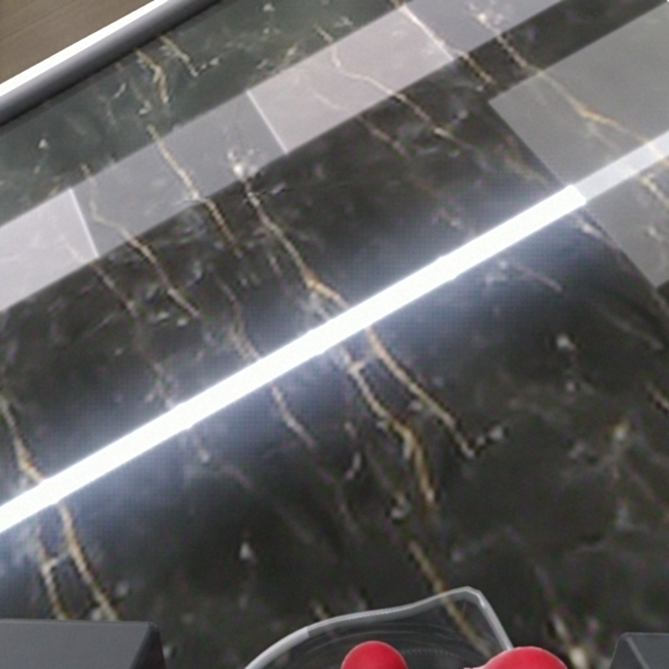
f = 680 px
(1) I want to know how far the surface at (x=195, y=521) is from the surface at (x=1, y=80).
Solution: The distance separating the surface at (x=195, y=521) and the surface at (x=1, y=80) is roughly 166.0 centimeters.
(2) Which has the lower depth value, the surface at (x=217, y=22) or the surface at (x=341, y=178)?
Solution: Between the surface at (x=341, y=178) and the surface at (x=217, y=22), the nearer to the camera turns out to be the surface at (x=341, y=178).
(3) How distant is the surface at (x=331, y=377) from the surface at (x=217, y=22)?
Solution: Taking depth into account, the surface at (x=217, y=22) and the surface at (x=331, y=377) are 23.5 centimeters apart.
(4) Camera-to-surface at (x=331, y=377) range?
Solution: From the look of it, the surface at (x=331, y=377) is 28.4 centimeters from the camera.
